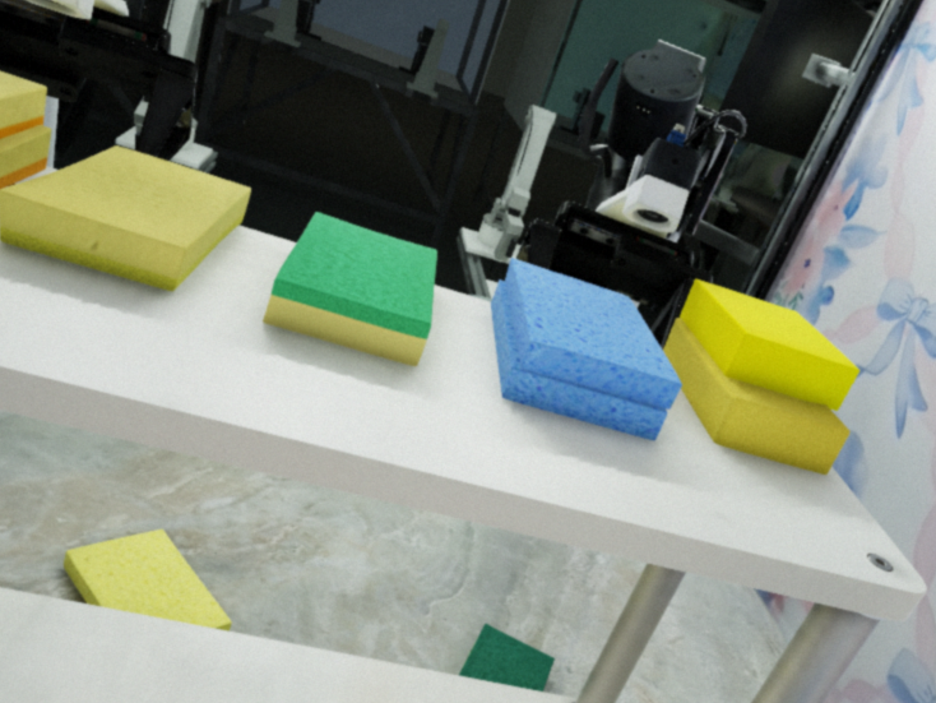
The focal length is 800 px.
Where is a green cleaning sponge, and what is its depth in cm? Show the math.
Location: (394, 299)
Edge pixels: (283, 265), (432, 308)
Span in the image = √((432 - 283)² + (308 - 265)²) = 155 px
Real span ≈ 6.6 cm
Depth = focal length · real span / span in the image = 800 · 6.6 / 155 = 34.1 cm
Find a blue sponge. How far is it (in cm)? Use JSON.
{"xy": [588, 351], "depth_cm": 35.5}
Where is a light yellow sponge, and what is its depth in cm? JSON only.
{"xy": [129, 192], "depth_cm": 35.4}
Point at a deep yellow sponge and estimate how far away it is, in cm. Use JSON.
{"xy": [750, 419], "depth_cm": 38.8}
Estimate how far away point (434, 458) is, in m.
0.29
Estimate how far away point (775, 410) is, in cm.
38.8
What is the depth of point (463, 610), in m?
0.75
